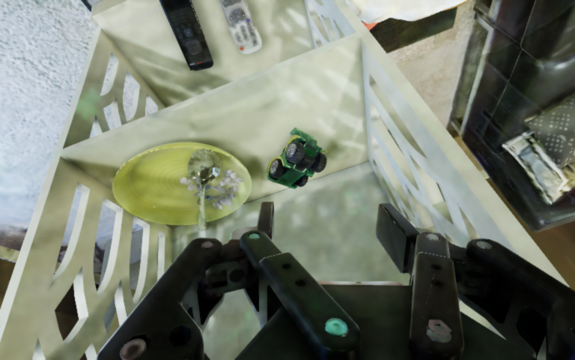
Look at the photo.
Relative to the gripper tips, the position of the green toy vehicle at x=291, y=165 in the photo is higher.
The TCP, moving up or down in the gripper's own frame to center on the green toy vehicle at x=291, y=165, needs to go 1.2 inches down.
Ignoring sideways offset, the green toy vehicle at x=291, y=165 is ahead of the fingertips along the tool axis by 8.2 inches.
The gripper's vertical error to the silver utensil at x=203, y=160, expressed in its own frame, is 1.0 inches down.
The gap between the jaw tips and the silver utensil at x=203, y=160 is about 10.2 inches.
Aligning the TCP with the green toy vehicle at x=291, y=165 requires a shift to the left.
